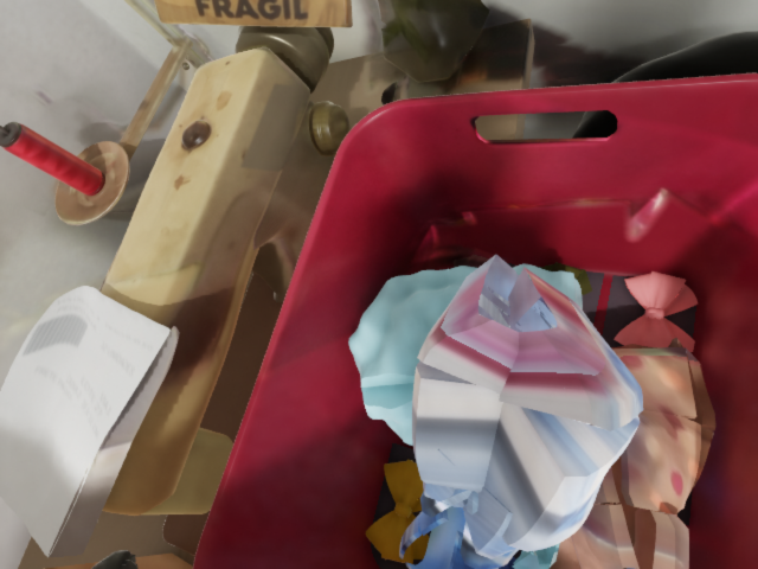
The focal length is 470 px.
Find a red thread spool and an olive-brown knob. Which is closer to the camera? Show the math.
Red thread spool: pixel (18, 145), depth ~ 50.9 cm
Olive-brown knob: pixel (322, 122), depth ~ 42.5 cm
Comparison: 42.5 < 50.9
Closer to the camera: olive-brown knob
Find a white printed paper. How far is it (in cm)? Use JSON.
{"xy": [94, 422], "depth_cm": 27.5}
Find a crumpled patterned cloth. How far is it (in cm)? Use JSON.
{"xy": [520, 429], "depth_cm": 21.5}
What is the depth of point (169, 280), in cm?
32.4
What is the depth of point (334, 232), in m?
0.34
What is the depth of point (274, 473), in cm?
30.1
